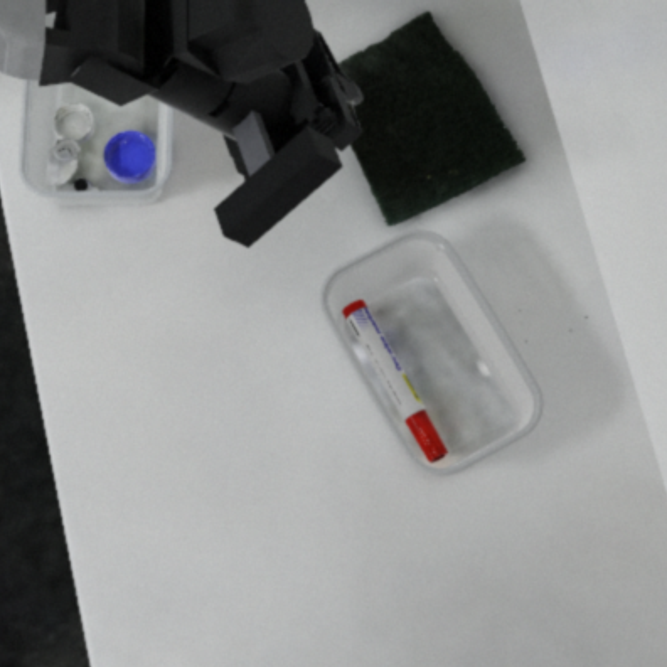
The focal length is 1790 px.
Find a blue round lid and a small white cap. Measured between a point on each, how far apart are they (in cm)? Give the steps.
Blue round lid: pixel (123, 154), depth ~ 139.2 cm
Small white cap: pixel (71, 125), depth ~ 140.1 cm
Offset across the image ~ 4.8 cm
Depth offset = 140.1 - 139.2 = 0.9 cm
Straight-line distance = sqrt(offset across the image**2 + depth offset**2) = sqrt(4.8**2 + 0.9**2) = 4.9 cm
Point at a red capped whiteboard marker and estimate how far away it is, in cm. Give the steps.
Pixel: (391, 373)
Opposite edges: (351, 303), (414, 414)
Size in the image = sqrt((414 - 351)**2 + (414 - 303)**2) = 128 px
Real size ~ 9.7 cm
Distance from the camera = focal length * real size / size in the image = 1790 * 9.7 / 128 = 135.6 cm
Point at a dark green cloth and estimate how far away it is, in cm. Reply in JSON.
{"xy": [408, 147], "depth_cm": 137.1}
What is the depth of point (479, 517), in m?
1.302
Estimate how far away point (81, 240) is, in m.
1.377
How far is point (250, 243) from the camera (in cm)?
121.1
